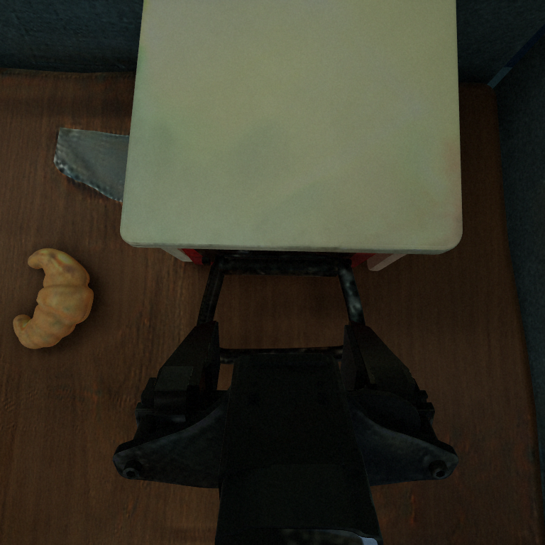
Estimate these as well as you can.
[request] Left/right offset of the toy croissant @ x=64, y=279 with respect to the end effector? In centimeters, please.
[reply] About 13.7 cm left.
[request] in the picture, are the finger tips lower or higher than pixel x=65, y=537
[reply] The finger tips are higher in the picture.
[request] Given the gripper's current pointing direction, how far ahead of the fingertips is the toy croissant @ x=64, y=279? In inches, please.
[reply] The toy croissant @ x=64, y=279: 3.3 in.
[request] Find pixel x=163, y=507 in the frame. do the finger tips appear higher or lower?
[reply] In the frame, the finger tips appear higher than pixel x=163, y=507.
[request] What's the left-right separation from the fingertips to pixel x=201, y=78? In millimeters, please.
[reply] Should be 37 mm left.
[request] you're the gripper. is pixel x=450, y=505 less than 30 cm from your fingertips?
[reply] Yes
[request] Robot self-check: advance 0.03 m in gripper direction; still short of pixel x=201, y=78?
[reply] Yes
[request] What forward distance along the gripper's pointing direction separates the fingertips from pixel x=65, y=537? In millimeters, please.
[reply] 14 mm.
